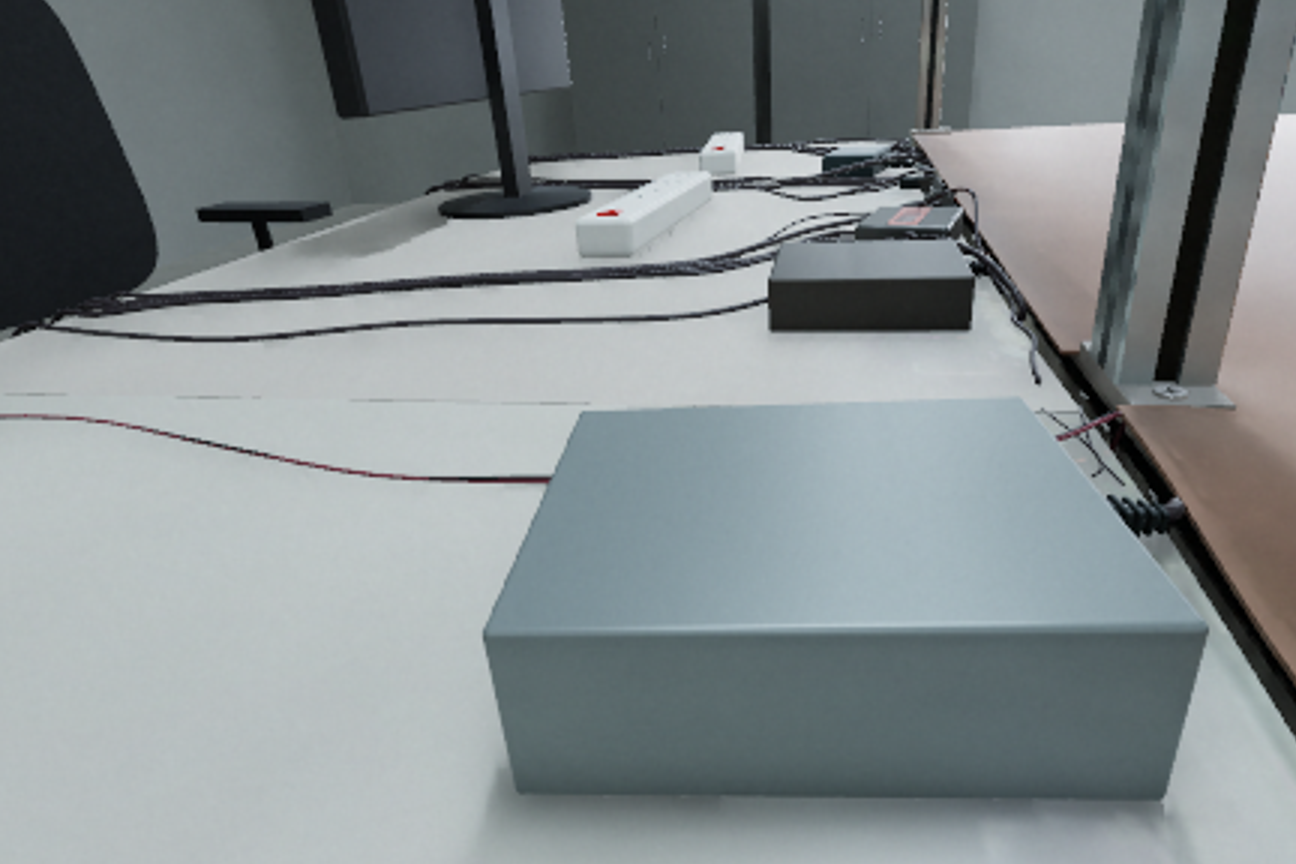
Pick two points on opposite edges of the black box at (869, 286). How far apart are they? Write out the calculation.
Actual size ≈ 12.0 cm
Endpoints: (768, 286), (975, 286)
Apparent size = 975 − 768 = 207 px
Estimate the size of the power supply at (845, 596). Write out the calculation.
Actual size ≈ 14.8 cm
Endpoints: (501, 593), (1187, 600)
Apparent size = √((1187 − 501)² + (600 − 593)²) = 686 px
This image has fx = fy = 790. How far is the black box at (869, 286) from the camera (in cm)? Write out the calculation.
Distance from the camera = focal length × actual size ÷ apparent size = 790 × 12.0 ÷ 207 = 45.8 cm
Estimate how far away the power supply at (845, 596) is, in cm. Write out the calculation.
Distance from the camera = focal length × actual size ÷ apparent size = 790 × 14.8 ÷ 686 = 17.0 cm
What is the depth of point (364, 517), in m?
0.32
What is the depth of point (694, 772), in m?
0.18
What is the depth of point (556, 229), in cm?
86.2
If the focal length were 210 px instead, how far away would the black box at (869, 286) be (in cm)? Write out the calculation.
Distance from the camera = focal length × actual size ÷ apparent size = 210 × 12.0 ÷ 207 = 12.2 cm
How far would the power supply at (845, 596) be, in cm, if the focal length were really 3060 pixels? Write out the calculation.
Distance from the camera = focal length × actual size ÷ apparent size = 3060 × 14.8 ÷ 686 = 66.0 cm
